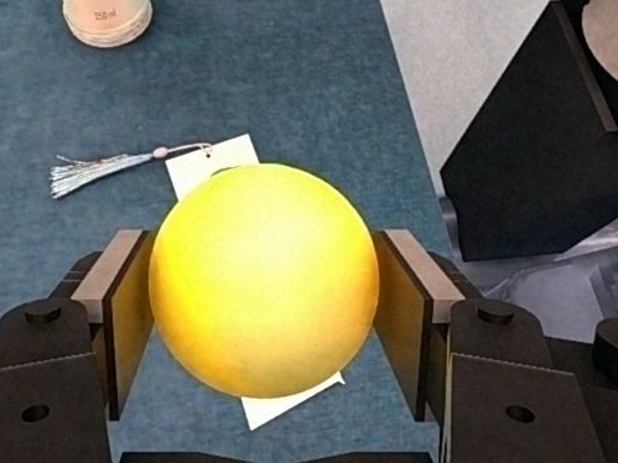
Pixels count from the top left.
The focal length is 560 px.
Measured from the camera, the white bookmark at (181, 166) is forty-two centimetres away.
From where the picture was taken, pixel (317, 124) is about forty-five centimetres away.
Out of the yellow ball at (276, 322) and pixel (364, 144), the one further from the camera is pixel (364, 144).
Looking at pixel (144, 121) and pixel (297, 277), the one further back is pixel (144, 121).
The actual distance between the yellow ball at (276, 322) and the white bookmark at (181, 166) is close to thirty-four centimetres.
